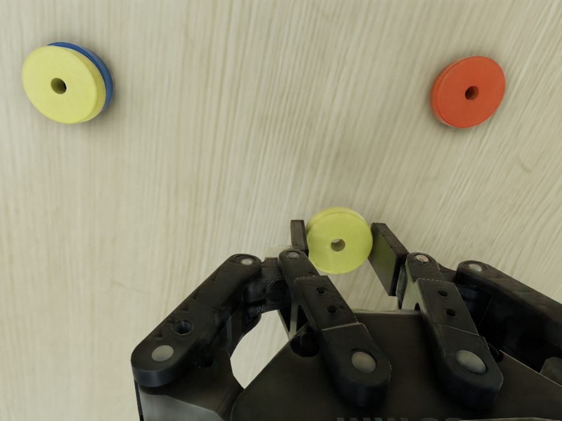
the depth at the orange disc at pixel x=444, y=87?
167 mm
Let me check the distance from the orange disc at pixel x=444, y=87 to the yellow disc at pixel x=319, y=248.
109 mm
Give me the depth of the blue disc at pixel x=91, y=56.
162 mm
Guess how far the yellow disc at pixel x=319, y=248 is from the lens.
163 mm
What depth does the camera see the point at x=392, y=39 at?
168 mm
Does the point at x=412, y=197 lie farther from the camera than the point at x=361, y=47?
Yes
